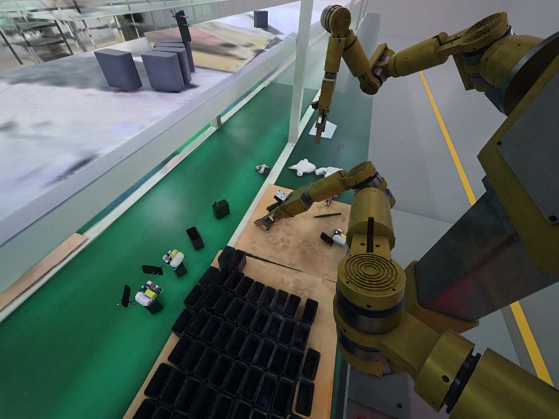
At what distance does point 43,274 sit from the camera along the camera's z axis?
0.613m

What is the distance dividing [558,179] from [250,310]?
0.609 meters

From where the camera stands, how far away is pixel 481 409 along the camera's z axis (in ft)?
0.569

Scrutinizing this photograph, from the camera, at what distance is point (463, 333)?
1.277 metres

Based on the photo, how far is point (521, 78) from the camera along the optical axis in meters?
0.445

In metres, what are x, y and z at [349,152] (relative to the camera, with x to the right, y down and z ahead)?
(0.353, -0.289, 1.135)

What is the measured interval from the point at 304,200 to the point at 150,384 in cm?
49.5

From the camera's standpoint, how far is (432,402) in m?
0.204

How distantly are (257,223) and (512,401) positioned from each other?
0.614 meters

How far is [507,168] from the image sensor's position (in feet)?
1.360

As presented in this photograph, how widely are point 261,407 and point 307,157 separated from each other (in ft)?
3.024

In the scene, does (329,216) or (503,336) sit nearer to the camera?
(329,216)

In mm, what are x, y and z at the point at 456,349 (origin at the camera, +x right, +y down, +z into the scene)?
(162, 128, 205)

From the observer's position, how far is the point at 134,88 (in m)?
0.393

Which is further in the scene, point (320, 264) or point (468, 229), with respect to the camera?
point (320, 264)

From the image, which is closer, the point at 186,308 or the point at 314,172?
the point at 186,308

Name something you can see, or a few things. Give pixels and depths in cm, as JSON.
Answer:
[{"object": "circuit board", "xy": [173, 256], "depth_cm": 60.6}, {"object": "cardboard sheet", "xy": [207, 42], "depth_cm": 66.0}, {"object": "black open-top container", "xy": [295, 367], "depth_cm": 49.8}]

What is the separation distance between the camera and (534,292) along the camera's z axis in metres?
0.449
